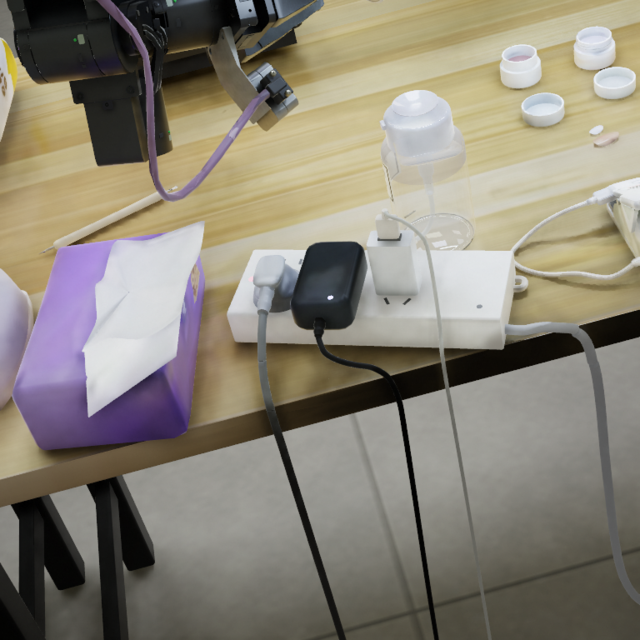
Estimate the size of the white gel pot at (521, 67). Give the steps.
Physical size ≈ 3.4 cm
Edge pixels: (500, 66), (540, 66)
Size in the image = 540 − 500 = 40 px
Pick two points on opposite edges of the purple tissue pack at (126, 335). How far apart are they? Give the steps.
Physical size ≈ 11.0 cm
Edge pixels: (34, 325), (198, 343)
Size in the image = √((198 − 34)² + (343 − 325)²) = 165 px
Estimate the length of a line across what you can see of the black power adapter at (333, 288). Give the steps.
Physical size ≈ 4.2 cm
Edge pixels: (297, 279), (360, 296)
Size in the image = √((360 − 297)² + (296 − 279)²) = 65 px
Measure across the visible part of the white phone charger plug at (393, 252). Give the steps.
Physical size ≈ 3.2 cm
Edge pixels: (368, 257), (416, 249)
Size in the image = √((416 − 368)² + (257 − 249)²) = 49 px
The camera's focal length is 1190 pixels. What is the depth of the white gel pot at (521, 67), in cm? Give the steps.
Distance = focal length × physical size ÷ size in the image = 1190 × 3.4 ÷ 40 = 101.2 cm
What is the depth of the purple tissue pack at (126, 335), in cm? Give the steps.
Distance = focal length × physical size ÷ size in the image = 1190 × 11.0 ÷ 165 = 79.3 cm
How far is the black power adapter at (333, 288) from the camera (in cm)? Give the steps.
Distance = focal length × physical size ÷ size in the image = 1190 × 4.2 ÷ 65 = 76.9 cm
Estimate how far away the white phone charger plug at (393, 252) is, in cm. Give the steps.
Distance = focal length × physical size ÷ size in the image = 1190 × 3.2 ÷ 49 = 77.7 cm
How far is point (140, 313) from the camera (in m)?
0.752
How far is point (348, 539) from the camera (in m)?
1.620
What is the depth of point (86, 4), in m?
0.770
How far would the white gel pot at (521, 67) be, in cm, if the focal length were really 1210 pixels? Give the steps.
Distance = focal length × physical size ÷ size in the image = 1210 × 3.4 ÷ 40 = 102.8 cm
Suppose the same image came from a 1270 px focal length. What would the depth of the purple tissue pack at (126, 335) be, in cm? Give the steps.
Distance = focal length × physical size ÷ size in the image = 1270 × 11.0 ÷ 165 = 84.7 cm
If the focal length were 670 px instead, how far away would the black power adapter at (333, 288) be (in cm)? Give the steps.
Distance = focal length × physical size ÷ size in the image = 670 × 4.2 ÷ 65 = 43.3 cm
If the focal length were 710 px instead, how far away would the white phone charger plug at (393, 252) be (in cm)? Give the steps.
Distance = focal length × physical size ÷ size in the image = 710 × 3.2 ÷ 49 = 46.4 cm
